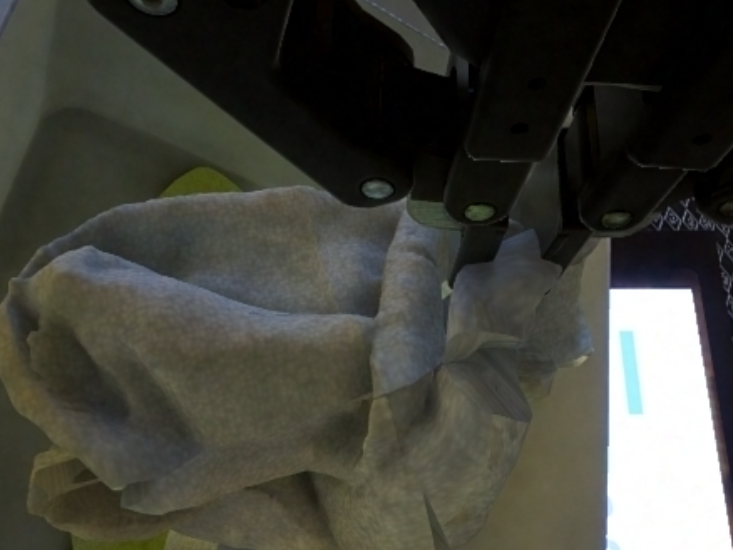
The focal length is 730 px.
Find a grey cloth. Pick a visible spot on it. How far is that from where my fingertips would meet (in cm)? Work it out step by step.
Where the fingertips would meet: at (496, 256), depth ~ 17.2 cm
Grey cloth: at (176, 378), depth ~ 15.4 cm
Ahead = object depth - fingertip depth = 15.4 - 17.2 = -1.8 cm
Right of the fingertips ~ -7.0 cm
Down from the fingertips ~ 2.8 cm
Total distance = sqrt(ahead**2 + right**2 + down**2) = sqrt((-1.8)**2 + (-7.0)**2 + 2.8**2) = 7.8 cm
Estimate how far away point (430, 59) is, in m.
0.374
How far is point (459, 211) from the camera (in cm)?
12.6
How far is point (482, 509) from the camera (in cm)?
17.7
